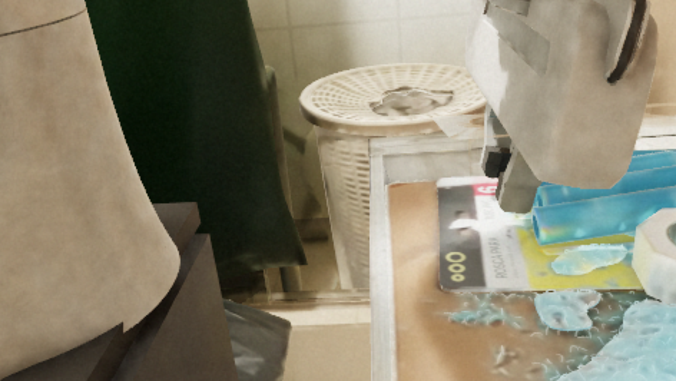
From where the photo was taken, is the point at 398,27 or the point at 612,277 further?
the point at 398,27

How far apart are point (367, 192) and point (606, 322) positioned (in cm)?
95.1

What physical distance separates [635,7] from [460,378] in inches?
6.25

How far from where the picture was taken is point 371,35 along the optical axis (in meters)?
1.70

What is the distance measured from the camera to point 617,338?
261 millimetres

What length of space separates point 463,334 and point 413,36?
1.50m

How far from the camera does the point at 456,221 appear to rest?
369 mm

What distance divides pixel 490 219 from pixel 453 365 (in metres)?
0.12

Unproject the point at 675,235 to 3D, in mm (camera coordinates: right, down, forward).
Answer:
(165, 22, 304)

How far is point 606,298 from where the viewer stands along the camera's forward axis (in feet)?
0.97

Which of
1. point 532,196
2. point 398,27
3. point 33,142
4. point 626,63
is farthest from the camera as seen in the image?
point 398,27

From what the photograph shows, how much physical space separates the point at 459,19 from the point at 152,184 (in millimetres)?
962

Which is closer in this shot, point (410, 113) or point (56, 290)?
point (56, 290)

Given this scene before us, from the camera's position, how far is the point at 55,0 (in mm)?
254

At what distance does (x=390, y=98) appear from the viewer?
4.435 ft

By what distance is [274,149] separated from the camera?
1.09 m

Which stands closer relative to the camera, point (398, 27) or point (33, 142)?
point (33, 142)

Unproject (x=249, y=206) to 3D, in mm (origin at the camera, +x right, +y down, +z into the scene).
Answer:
(-162, 30, 1148)

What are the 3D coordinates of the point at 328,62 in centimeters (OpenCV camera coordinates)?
(-2.6, -36.2, 173.8)

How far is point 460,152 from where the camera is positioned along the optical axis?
0.47 m

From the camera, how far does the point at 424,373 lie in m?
0.26

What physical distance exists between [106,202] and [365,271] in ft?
3.52

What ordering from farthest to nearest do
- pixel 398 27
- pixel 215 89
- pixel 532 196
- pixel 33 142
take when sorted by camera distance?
1. pixel 398 27
2. pixel 215 89
3. pixel 532 196
4. pixel 33 142
